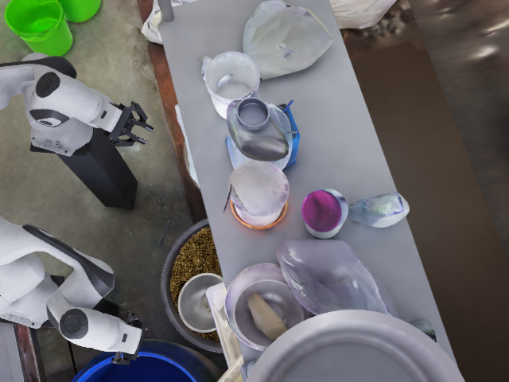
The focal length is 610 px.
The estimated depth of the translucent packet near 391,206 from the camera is 1.55m.
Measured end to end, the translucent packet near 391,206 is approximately 0.16m.
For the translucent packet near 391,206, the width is 0.09m.
